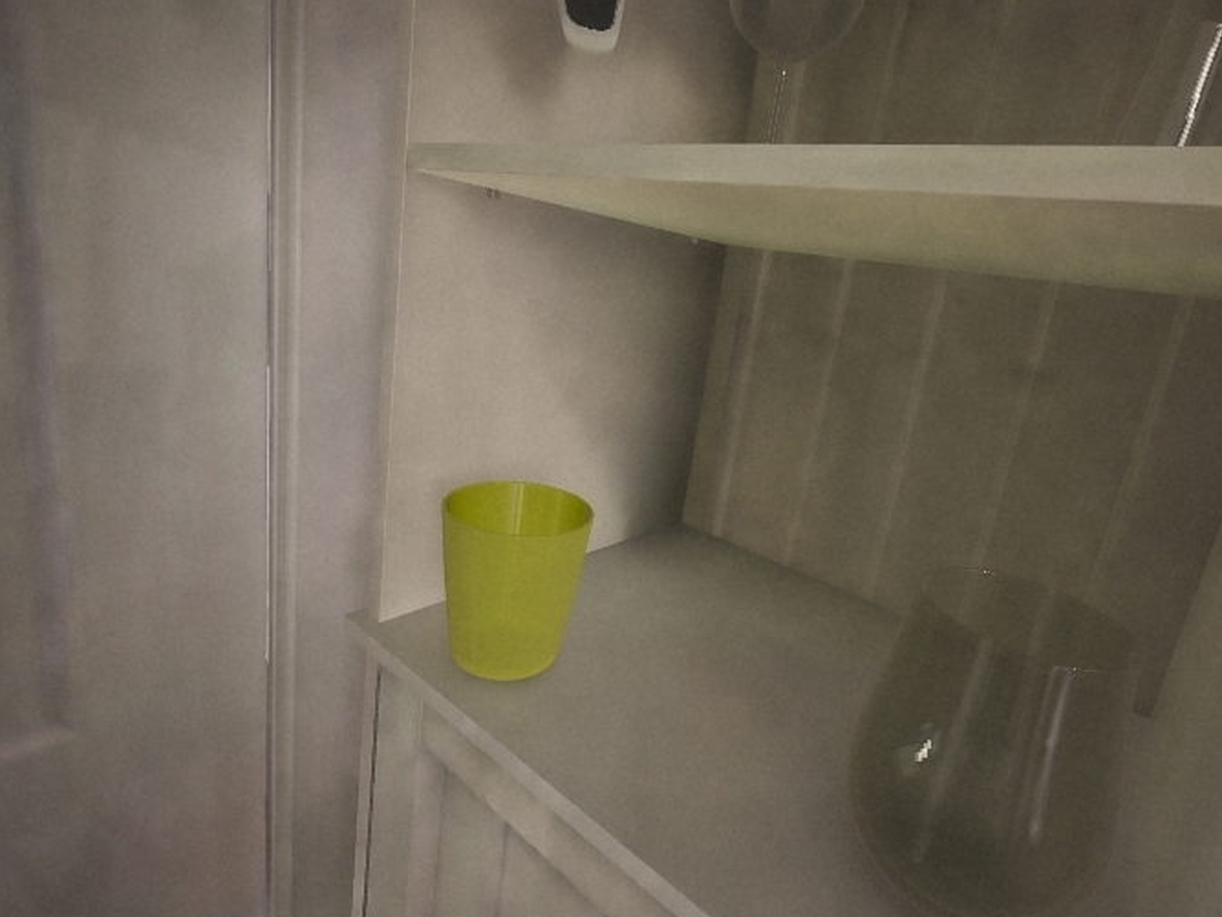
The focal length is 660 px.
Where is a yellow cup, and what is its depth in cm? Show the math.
Location: (509, 529)
Edge pixels: (517, 481), (517, 679)
Size in the image = 679 - 481 = 198 px
Physical size: about 10.4 cm
Depth = focal length * physical size / size in the image = 660 * 10.4 / 198 = 34.7 cm
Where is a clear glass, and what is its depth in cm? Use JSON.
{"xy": [1027, 751], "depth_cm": 20.4}
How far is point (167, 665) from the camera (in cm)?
45.3
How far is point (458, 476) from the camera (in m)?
0.38
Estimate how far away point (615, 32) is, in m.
0.27
